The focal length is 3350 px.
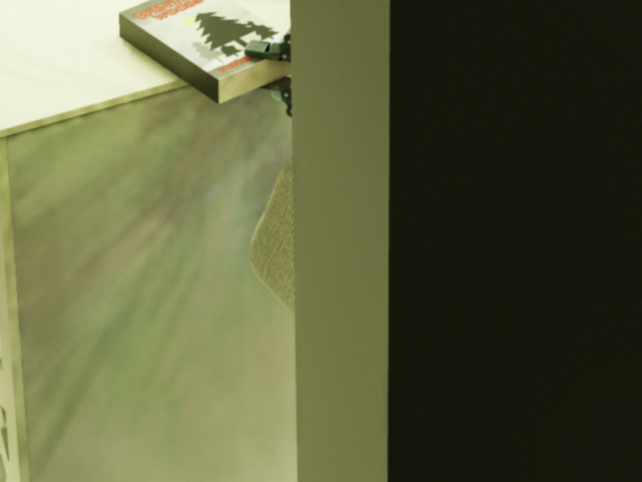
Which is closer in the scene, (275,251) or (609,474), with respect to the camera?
(609,474)

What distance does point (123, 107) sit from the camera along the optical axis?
343.4cm

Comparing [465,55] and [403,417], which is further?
[403,417]

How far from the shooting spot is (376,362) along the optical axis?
6.629 feet

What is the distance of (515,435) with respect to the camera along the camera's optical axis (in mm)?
2085

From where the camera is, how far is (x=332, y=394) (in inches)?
82.80

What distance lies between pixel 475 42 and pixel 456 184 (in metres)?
0.094

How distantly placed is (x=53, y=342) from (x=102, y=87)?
29.4 cm

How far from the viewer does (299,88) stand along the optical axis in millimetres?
2018

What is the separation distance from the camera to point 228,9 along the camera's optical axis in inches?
137.98

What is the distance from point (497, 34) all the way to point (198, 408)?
1.832 m

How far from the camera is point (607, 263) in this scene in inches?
80.42

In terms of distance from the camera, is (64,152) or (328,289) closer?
(328,289)

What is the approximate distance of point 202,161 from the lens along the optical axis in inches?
138.64

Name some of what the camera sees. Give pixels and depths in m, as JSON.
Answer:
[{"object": "book", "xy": [187, 27], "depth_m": 3.478}]

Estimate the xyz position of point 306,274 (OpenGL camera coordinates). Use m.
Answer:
(-0.009, -0.021, -2.089)

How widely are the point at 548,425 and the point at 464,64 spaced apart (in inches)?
11.42

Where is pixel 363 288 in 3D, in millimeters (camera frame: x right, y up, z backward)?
(25, -29, -2009)
